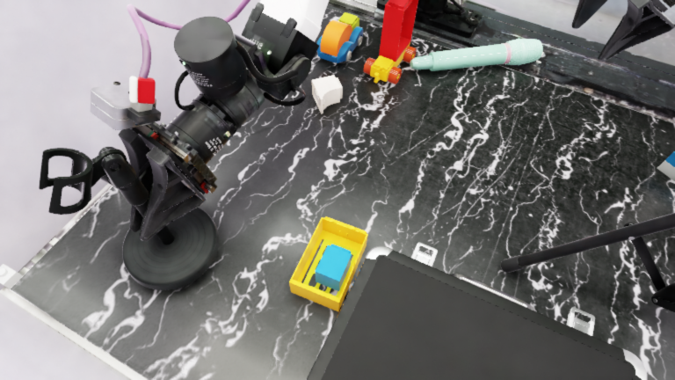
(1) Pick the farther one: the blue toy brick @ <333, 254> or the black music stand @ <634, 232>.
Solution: Probably the blue toy brick.
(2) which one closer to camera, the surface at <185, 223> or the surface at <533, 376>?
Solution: The surface at <533, 376>.
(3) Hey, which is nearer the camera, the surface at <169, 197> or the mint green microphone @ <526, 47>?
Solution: That would be the surface at <169, 197>.
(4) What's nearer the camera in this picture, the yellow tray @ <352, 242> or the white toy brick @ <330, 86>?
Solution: The yellow tray is in front.
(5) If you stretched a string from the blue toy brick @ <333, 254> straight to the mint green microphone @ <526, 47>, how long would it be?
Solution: That's roughly 518 millimetres.
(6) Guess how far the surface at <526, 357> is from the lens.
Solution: That's 433 millimetres.
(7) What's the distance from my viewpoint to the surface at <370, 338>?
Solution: That's 441 millimetres.
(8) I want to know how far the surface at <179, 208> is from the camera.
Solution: About 496 millimetres.
